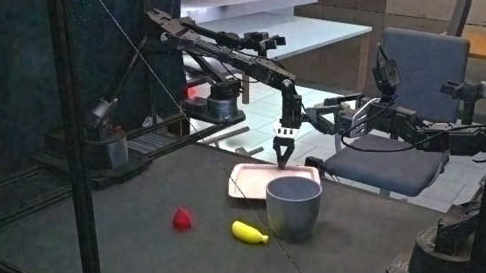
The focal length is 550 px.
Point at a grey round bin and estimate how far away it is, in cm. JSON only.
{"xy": [296, 202], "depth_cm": 114.9}
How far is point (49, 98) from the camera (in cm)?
156.6
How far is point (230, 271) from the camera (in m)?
1.10
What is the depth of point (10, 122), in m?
1.46
